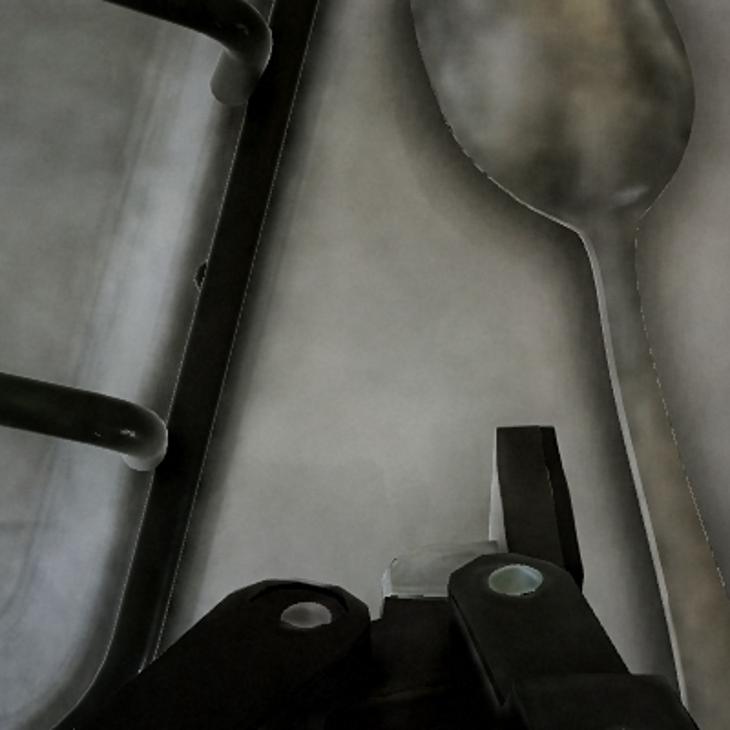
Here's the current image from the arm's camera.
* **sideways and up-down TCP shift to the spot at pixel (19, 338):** left 10 centimeters and up 0 centimeters
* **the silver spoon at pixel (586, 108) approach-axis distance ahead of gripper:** 5 centimeters
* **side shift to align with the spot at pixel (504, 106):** left 2 centimeters
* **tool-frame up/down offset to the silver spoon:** up 4 centimeters
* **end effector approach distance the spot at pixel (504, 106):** 5 centimeters
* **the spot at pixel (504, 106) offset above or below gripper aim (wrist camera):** up 4 centimeters
